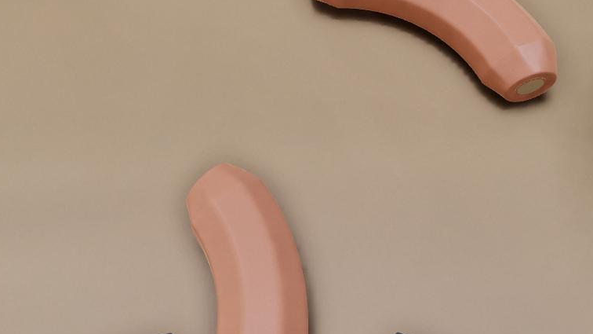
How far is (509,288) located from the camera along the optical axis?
154 millimetres

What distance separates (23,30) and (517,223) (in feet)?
0.420

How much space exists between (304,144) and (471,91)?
0.142ft

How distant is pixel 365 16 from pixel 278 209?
2.53 inches

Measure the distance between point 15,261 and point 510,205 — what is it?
0.109 m

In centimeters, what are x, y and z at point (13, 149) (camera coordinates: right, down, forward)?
(-6.5, -0.4, 16.5)

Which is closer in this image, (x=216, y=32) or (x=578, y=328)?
(x=578, y=328)

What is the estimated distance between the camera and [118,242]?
156 mm

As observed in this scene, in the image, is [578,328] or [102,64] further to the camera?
[102,64]

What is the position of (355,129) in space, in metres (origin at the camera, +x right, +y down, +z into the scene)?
(0.014, -0.009, 0.169)

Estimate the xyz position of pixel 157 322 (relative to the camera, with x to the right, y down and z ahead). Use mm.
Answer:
(-29, 32, 148)

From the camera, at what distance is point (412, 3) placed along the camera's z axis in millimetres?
171

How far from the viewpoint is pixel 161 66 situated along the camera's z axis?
17.6cm

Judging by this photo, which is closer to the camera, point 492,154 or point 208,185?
point 208,185

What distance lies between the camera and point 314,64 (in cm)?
17.7

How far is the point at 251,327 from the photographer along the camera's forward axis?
0.131 m

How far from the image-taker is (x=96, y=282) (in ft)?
0.497

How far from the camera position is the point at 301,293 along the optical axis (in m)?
0.138

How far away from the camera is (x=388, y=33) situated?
18.2 centimetres

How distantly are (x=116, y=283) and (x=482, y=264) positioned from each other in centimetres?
7.8

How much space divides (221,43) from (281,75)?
0.018 metres
